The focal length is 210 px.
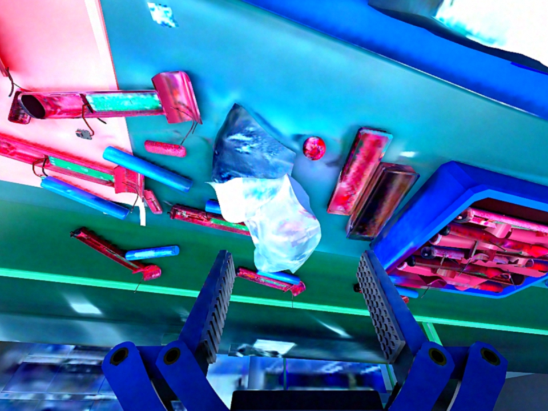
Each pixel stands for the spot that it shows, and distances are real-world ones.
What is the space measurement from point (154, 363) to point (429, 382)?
0.335 ft

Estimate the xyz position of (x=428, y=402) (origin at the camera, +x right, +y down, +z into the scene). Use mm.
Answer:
(51, 65, 69)

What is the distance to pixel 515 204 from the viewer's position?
0.34 m

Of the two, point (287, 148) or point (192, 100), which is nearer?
point (192, 100)

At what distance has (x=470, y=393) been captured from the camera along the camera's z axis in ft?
0.23

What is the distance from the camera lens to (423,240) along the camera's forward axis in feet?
1.28

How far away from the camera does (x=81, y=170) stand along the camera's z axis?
0.41 metres

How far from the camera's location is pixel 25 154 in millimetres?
395

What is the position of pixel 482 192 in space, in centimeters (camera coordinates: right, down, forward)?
(31.5, -2.1, 30.7)

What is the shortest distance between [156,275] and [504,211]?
83.9 centimetres

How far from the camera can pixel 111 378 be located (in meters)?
0.08

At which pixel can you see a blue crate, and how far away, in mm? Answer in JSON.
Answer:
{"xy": [488, 244], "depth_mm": 384}

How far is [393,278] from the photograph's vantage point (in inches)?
20.02

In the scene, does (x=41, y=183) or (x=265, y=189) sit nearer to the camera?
(x=265, y=189)

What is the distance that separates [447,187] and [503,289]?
43.8 cm

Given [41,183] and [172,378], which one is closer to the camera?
[172,378]

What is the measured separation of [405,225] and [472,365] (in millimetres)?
424

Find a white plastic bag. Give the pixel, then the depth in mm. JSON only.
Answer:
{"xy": [280, 242], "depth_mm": 373}

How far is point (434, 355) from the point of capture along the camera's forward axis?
0.08 metres
